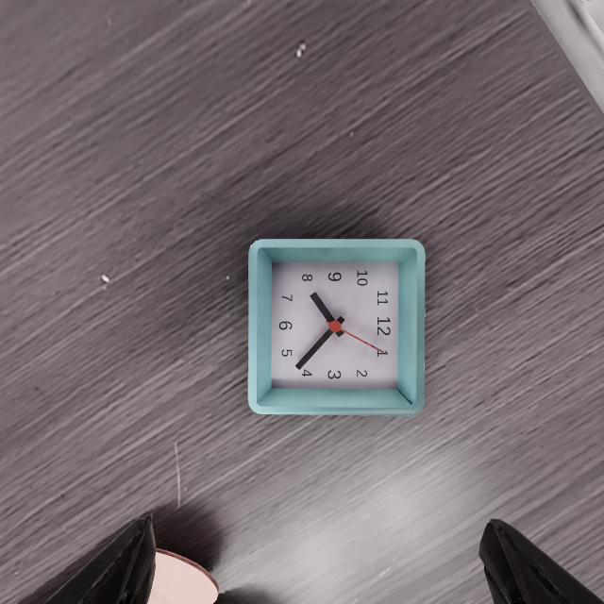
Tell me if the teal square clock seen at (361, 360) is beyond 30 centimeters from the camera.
no
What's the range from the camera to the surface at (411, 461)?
14.1 centimeters
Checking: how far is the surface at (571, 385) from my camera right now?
13.9 centimeters
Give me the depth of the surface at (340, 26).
14.1 centimeters
